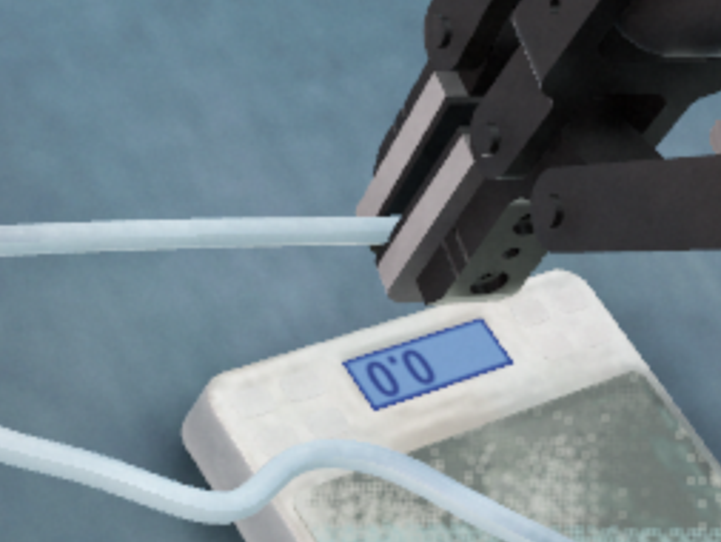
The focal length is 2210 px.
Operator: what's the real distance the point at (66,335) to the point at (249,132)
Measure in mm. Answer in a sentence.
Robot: The 3D distance between the point at (66,335) and the point at (249,132) comes to 78 mm.
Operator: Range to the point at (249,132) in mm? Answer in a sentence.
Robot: The estimated depth of the point at (249,132) from the camera is 490 mm.
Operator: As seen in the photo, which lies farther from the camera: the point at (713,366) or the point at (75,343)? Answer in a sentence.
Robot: In terms of distance to the camera, between the point at (713,366) and the point at (75,343) the larger belongs to the point at (713,366).
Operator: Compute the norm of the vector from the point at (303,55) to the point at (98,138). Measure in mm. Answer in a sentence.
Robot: The distance from the point at (303,55) to the point at (98,138) is 65 mm.
